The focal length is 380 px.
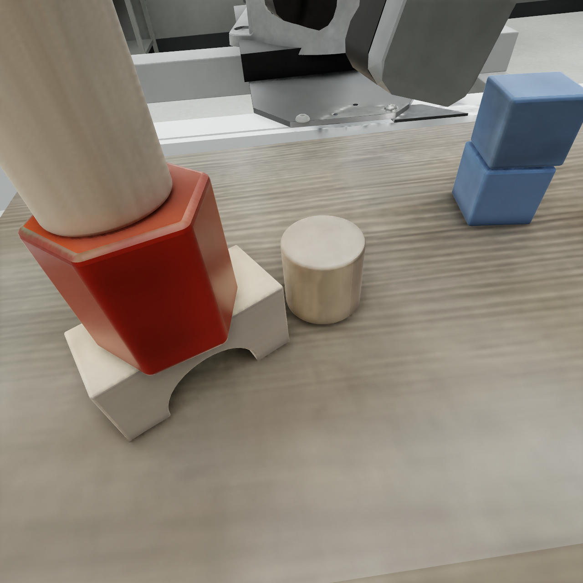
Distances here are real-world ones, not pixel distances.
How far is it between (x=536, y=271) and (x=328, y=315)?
0.291ft

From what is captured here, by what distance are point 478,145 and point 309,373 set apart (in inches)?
4.87

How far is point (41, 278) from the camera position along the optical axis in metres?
0.170

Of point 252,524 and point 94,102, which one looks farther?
point 252,524

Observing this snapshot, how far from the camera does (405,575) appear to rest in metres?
0.089

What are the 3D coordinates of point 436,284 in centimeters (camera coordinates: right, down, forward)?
(5.8, -0.3, 15.3)

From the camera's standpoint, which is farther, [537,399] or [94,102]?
[537,399]

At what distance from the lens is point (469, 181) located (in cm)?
17.3

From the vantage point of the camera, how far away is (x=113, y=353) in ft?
0.334

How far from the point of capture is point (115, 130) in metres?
0.066

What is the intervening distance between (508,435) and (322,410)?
5.4 cm

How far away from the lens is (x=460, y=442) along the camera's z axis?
0.110 meters

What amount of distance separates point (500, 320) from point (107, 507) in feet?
0.456

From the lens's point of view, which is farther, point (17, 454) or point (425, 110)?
point (425, 110)

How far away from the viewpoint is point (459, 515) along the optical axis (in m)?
0.097

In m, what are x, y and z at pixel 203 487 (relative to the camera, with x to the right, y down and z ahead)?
(-0.024, 0.054, 0.105)

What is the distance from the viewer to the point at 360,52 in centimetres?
6.1

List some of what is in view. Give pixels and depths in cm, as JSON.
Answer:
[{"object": "blue block", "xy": [520, 120], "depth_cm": 14.2}, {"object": "red hexagonal block", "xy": [133, 276], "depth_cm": 7.7}, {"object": "short wooden cylinder", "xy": [336, 279], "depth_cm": 12.5}]
